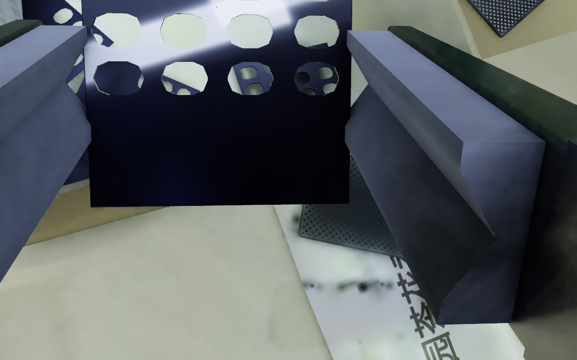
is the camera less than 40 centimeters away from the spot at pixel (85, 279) Yes
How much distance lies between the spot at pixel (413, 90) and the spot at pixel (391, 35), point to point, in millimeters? The distance is about 39 millimeters.
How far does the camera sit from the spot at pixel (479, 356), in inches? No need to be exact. Approximately 11 inches.
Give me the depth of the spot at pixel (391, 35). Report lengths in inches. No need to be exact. About 4 inches from the camera.
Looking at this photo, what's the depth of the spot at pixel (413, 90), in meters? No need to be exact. Roughly 0.07 meters from the viewpoint.
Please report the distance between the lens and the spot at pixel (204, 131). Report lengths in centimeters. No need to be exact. Approximately 11 centimeters.
